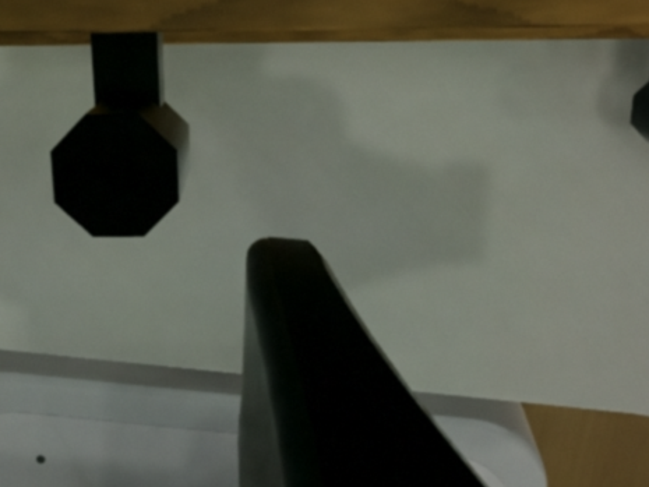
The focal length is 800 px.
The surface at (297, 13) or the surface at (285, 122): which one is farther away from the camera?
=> The surface at (285, 122)
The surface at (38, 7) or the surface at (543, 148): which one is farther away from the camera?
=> The surface at (543, 148)
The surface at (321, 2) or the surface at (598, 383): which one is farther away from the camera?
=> The surface at (598, 383)
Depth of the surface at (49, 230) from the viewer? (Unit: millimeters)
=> 185 millimetres
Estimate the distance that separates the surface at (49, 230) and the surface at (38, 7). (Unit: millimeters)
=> 121 millimetres
